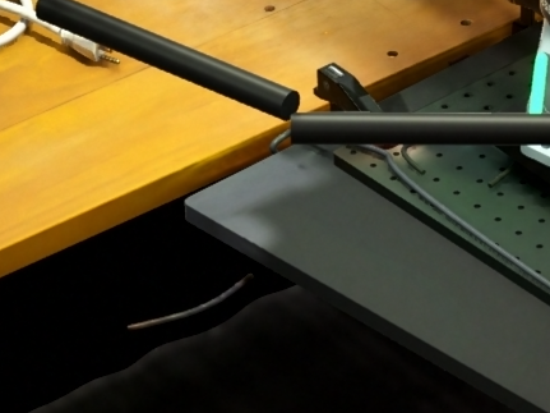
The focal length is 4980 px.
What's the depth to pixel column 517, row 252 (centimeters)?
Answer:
404
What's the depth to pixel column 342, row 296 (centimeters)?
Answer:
402
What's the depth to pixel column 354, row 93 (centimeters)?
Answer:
418
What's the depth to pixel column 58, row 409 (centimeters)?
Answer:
516
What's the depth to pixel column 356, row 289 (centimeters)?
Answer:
402
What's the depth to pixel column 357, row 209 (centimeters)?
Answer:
411
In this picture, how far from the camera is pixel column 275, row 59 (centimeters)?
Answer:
433
